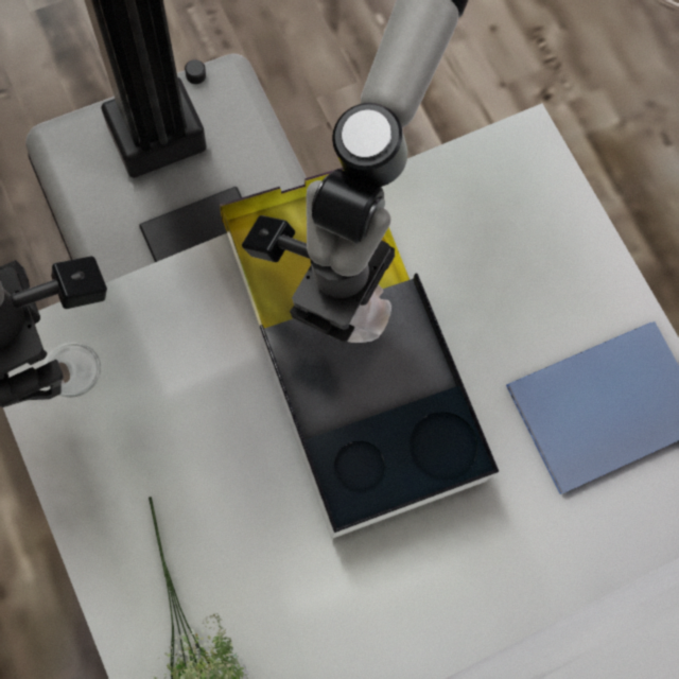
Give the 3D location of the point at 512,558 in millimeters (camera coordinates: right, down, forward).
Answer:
(205, 259, 1164)

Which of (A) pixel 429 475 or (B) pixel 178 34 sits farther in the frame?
(B) pixel 178 34

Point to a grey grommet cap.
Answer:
[82, 364]

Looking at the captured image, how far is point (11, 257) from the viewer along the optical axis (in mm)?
2023

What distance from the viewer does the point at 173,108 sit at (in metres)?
1.704

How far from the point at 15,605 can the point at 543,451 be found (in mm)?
1124

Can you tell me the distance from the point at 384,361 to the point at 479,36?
1.317 metres

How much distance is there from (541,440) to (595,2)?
1.452 m

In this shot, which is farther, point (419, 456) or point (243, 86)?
point (243, 86)

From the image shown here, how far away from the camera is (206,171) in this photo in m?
1.888

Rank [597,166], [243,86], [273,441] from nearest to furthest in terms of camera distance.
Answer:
[273,441] < [243,86] < [597,166]

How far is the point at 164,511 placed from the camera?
115.6 centimetres

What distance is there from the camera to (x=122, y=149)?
1.800 m

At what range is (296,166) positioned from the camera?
191.3 centimetres

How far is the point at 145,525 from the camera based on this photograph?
115.1 cm

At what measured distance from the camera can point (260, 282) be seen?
48.56 inches

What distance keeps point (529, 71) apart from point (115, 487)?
1.483 meters

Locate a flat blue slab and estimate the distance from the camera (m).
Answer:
(637, 367), 1.228 m

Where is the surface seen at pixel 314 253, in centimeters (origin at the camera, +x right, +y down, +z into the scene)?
(-2.4, -8.4, 95.7)
